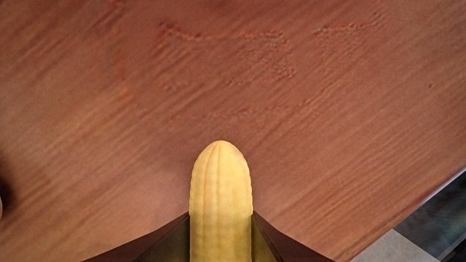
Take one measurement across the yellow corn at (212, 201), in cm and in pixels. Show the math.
Physical span ≈ 2.9 cm
Opposite edges: (189, 201), (252, 201)
Span in the image = 252 − 189 = 63 px
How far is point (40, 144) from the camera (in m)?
0.131
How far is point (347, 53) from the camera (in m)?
0.135
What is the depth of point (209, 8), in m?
0.129
